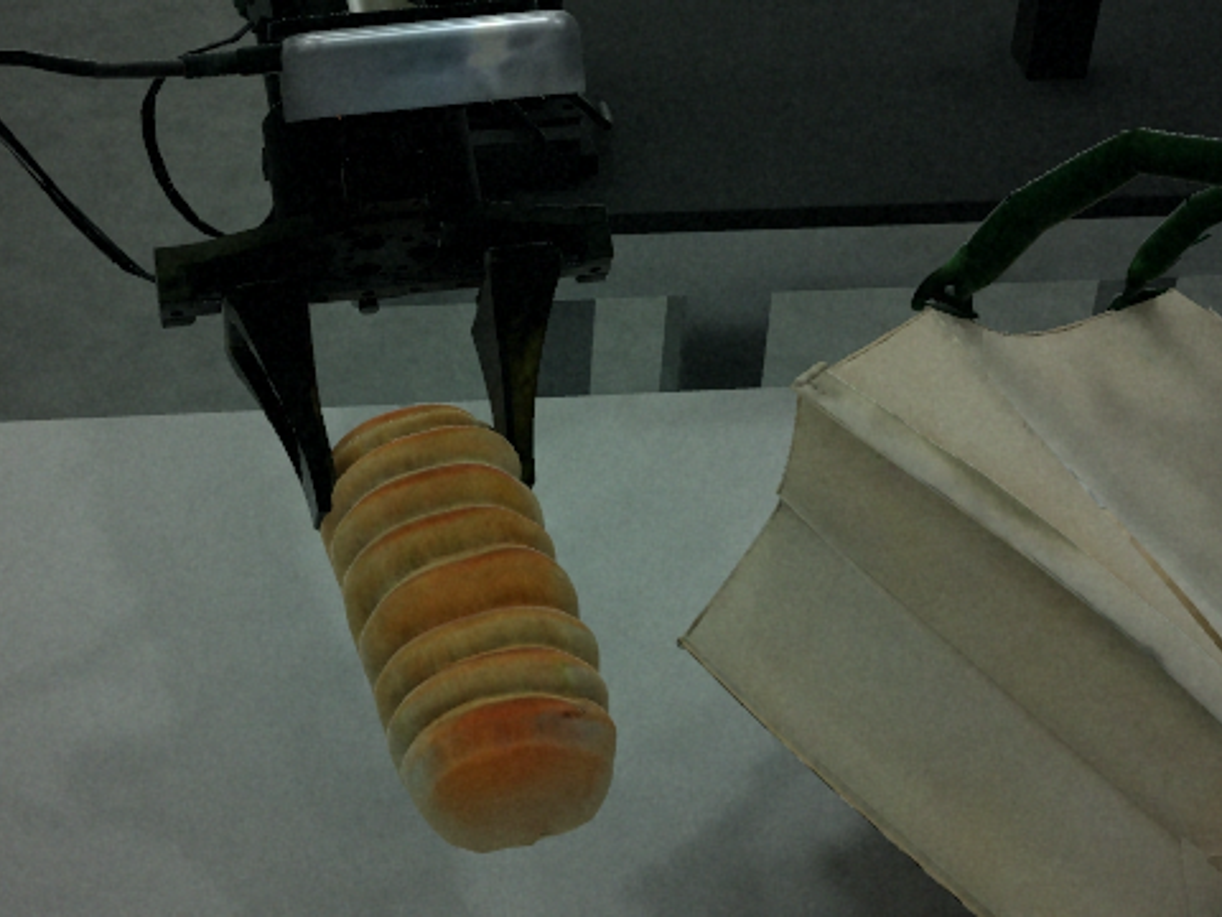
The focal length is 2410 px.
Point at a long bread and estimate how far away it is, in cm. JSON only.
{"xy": [528, 765], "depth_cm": 65.4}
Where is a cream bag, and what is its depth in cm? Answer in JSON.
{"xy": [1065, 780], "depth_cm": 70.0}
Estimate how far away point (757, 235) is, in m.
1.053
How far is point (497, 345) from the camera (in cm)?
74.5
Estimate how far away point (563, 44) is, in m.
0.706
